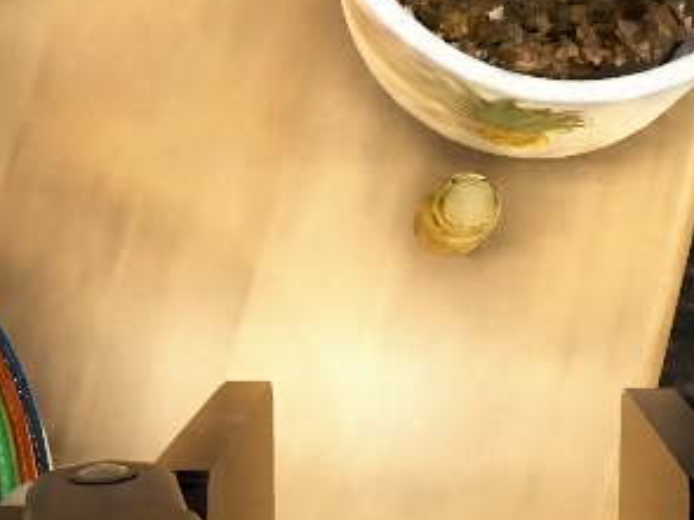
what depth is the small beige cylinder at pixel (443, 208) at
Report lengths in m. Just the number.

0.22

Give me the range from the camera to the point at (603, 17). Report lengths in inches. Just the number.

8

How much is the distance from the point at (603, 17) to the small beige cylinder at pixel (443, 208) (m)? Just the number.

0.04

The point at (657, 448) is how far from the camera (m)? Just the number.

0.12

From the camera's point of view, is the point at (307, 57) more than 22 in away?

no

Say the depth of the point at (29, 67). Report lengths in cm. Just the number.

25

